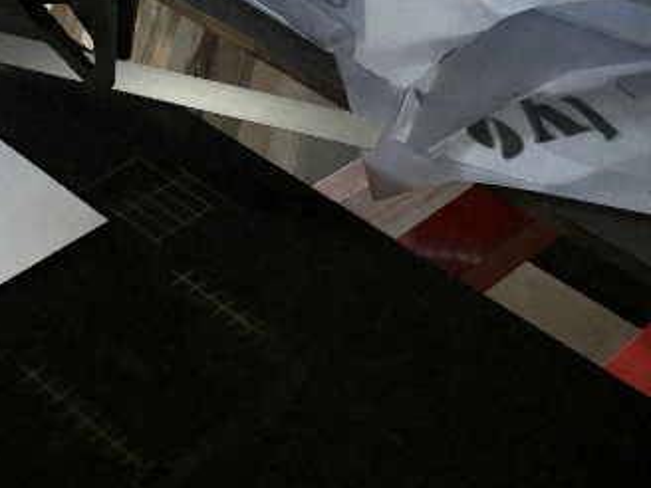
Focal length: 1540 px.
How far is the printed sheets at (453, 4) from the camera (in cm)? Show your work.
Real size ≈ 10.4 cm
Edge pixels: (359, 4), (539, 4)
Size in the image = 539 - 359 = 180 px
Distance from the camera = focal length × real size / size in the image = 1540 × 10.4 / 180 = 89.0 cm
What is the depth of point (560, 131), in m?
0.868
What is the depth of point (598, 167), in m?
0.843
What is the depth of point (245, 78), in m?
1.494
